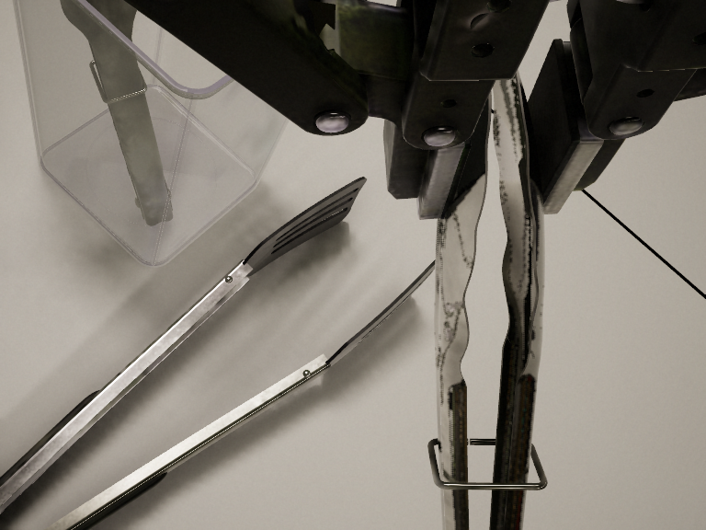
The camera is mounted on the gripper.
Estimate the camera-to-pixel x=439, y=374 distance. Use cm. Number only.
18
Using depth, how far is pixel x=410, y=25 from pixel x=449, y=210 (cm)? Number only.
5
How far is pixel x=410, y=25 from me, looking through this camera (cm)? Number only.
12
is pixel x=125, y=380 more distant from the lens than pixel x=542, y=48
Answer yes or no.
No
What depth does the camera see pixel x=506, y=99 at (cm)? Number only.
17
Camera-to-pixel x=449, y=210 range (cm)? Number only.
16
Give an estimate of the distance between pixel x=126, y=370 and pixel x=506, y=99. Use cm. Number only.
25
